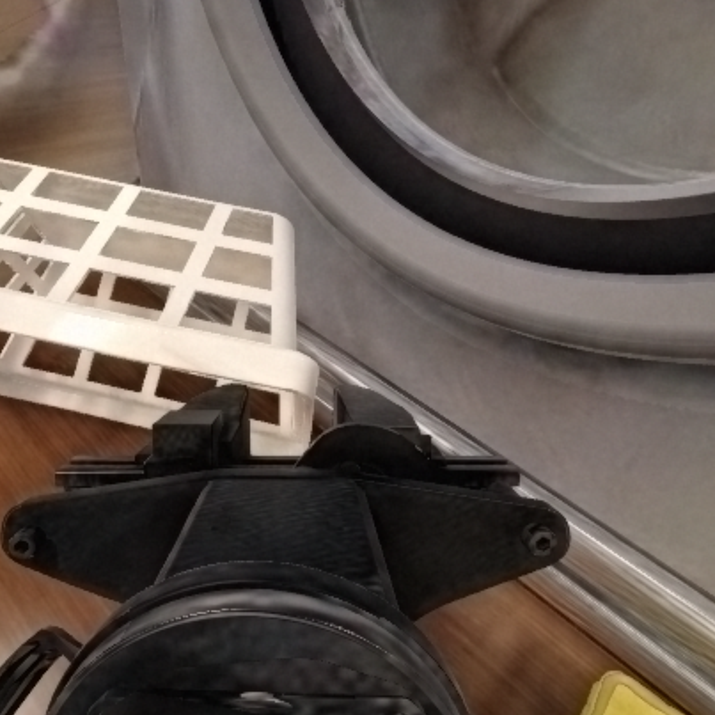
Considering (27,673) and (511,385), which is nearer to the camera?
(27,673)

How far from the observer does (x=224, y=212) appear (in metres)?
0.151

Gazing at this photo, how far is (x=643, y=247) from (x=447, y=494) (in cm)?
7.6

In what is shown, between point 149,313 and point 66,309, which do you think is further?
point 149,313

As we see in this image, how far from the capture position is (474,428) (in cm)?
18.1

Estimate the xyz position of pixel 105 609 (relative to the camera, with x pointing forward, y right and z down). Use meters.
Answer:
(0.147, -0.083, 0.083)

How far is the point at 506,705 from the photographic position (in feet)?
0.507

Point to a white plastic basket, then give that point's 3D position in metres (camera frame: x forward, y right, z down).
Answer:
(130, 235), at (0.177, -0.089, -0.047)

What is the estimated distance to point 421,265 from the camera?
0.135 m

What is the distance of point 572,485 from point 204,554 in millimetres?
141

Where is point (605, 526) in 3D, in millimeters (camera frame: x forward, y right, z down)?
(166, 79, 55)

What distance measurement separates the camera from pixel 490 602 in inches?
7.02

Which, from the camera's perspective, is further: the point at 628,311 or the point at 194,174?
the point at 194,174

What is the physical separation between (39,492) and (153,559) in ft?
0.408

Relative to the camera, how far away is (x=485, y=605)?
17.7 cm

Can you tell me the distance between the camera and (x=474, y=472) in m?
0.105

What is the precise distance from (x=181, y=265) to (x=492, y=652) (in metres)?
0.182

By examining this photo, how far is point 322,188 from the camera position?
5.67 inches
